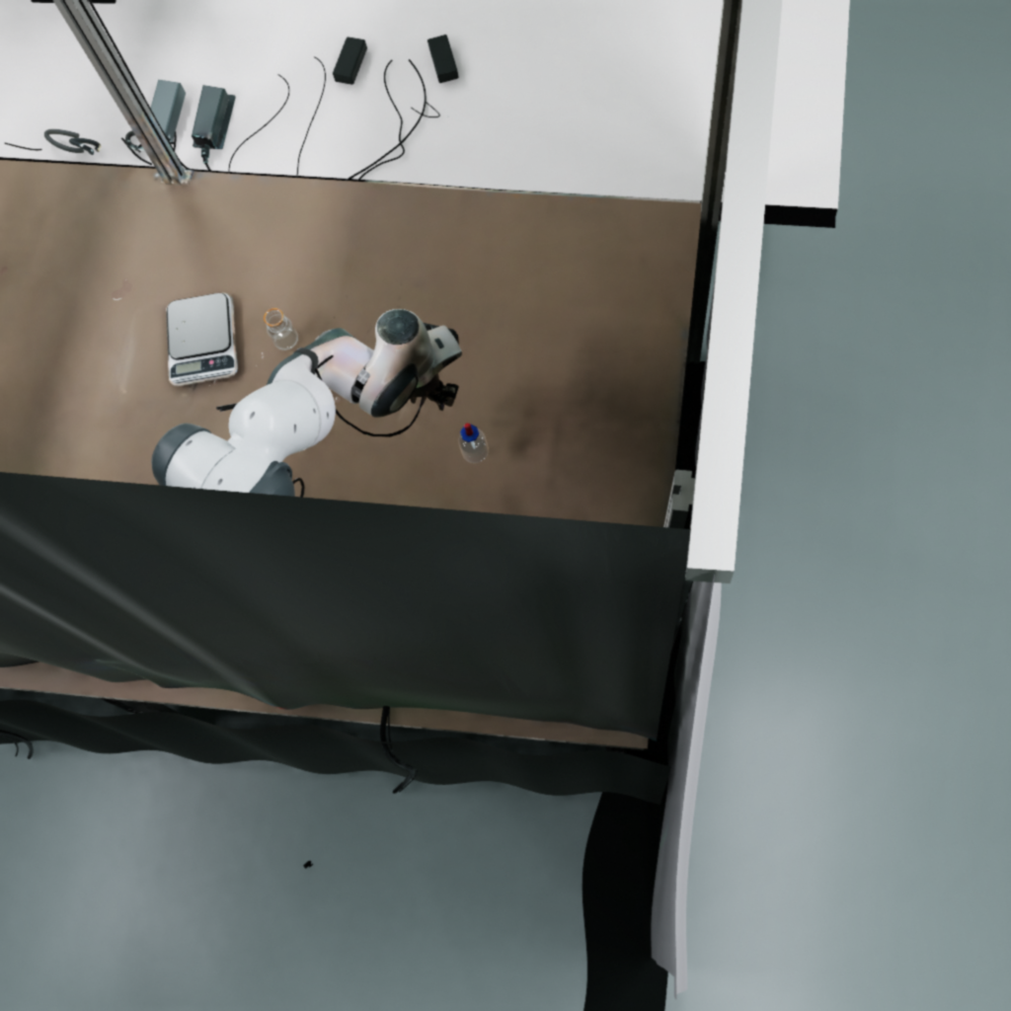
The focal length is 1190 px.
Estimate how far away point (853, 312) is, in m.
3.249
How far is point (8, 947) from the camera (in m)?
2.887
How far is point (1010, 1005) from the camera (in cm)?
264.1
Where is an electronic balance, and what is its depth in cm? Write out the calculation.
Pixel: (196, 333)
Edges: (166, 341), (235, 337)
Apparent span = sqrt((235 - 166)^2 + (341 - 337)^2) = 69 px
Physical span ≈ 14.8 cm
Depth = focal length * physical span / apparent span = 1190 * 14.8 / 69 = 255.2 cm
